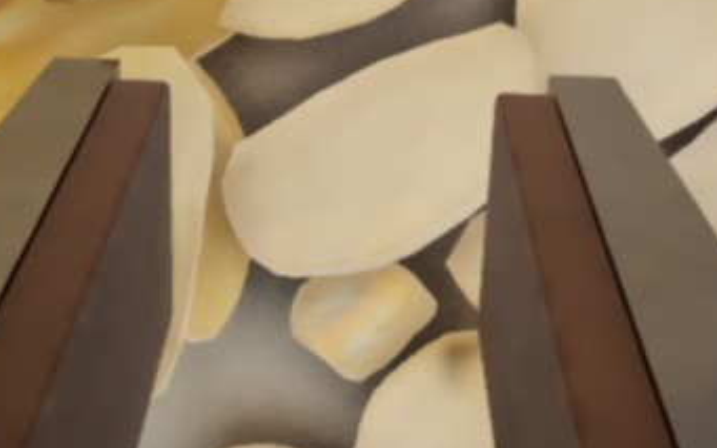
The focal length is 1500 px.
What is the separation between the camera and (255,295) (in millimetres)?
180

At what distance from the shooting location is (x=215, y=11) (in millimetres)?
148

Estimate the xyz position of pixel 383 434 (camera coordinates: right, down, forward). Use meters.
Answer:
(0.003, 0.024, 0.172)

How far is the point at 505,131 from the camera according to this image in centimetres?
7.8

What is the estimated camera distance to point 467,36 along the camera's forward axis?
151mm

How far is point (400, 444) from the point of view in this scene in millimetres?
172

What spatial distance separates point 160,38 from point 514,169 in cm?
7.8

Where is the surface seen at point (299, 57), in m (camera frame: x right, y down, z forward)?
(-0.007, -0.018, 0.166)

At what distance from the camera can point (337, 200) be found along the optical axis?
0.15 m

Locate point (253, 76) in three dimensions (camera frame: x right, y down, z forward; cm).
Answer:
(-1.2, -1.6, 16.7)

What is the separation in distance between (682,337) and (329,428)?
13.4 centimetres

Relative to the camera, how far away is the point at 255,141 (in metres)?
0.15

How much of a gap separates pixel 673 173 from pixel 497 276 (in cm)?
1.2

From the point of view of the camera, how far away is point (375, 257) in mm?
155

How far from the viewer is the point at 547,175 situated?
0.07m

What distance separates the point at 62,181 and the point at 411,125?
0.281 ft
